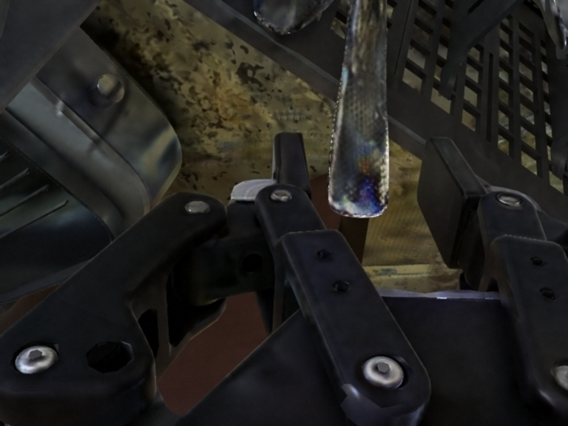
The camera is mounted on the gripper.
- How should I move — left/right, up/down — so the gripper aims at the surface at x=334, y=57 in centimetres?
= 0.6 to the left, then 2.5 up
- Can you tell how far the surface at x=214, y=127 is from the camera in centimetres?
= 39.2
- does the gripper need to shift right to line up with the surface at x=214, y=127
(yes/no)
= No
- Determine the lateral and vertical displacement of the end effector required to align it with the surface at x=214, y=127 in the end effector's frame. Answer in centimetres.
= 6.6 to the left, then 7.7 down
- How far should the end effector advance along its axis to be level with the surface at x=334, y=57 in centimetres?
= 2.2
